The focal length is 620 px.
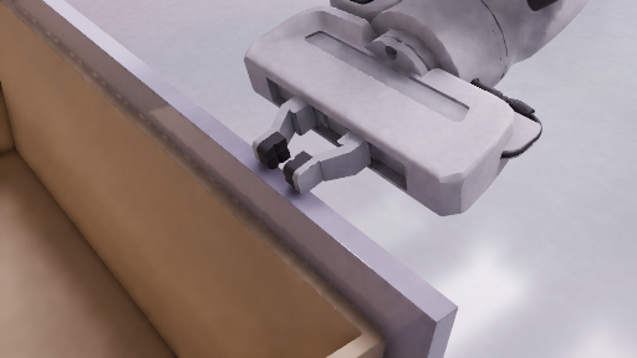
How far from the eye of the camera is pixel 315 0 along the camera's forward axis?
1958 millimetres

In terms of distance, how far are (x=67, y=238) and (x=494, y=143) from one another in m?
0.558

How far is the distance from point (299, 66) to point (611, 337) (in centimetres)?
69.9

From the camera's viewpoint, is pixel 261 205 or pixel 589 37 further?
pixel 589 37

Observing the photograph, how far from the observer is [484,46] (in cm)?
40.1

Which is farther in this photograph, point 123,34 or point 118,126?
point 123,34

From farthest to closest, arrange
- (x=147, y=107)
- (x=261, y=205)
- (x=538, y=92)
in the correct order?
(x=538, y=92), (x=147, y=107), (x=261, y=205)

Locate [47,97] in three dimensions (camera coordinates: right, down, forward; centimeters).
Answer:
(-29.0, -8.7, 66.6)

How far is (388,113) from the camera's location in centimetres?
37.5

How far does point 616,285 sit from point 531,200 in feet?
0.742

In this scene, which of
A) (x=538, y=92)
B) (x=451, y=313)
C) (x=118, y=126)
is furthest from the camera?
(x=538, y=92)

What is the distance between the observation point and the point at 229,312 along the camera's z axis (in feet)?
1.544

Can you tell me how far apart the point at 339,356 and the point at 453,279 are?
26.19 inches

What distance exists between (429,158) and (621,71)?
5.152 ft

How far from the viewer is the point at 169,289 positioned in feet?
1.835

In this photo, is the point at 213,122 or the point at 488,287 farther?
the point at 488,287

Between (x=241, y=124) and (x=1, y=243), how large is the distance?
63.5cm

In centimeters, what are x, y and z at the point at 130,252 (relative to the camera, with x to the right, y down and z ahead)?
(-18.7, 7.3, 61.7)

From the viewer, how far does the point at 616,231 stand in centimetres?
109.0

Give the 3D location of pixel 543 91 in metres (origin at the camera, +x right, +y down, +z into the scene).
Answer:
(0.557, -0.218, 1.543)

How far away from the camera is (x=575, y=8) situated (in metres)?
0.449

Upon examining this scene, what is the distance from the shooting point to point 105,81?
1.792ft

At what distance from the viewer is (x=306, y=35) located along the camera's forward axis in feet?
1.468
